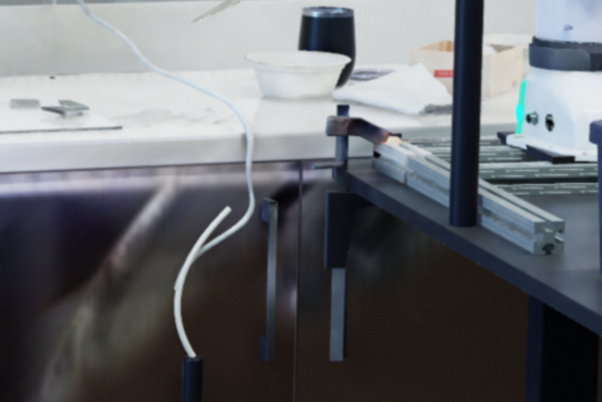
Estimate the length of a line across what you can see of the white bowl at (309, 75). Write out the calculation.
True size ≈ 12.3 cm
Edge pixels: (254, 73), (339, 77)
Size in pixels = √((339 - 254)² + (77 - 73)²) = 85 px
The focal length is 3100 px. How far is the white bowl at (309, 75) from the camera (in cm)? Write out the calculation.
Depth = focal length × true size / size in pixels = 3100 × 12.3 / 85 = 448.6 cm
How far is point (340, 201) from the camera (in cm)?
413.7
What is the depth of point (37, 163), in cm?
407.3
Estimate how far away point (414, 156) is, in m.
4.04
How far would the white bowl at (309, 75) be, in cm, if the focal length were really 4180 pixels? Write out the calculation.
Depth = focal length × true size / size in pixels = 4180 × 12.3 / 85 = 604.9 cm
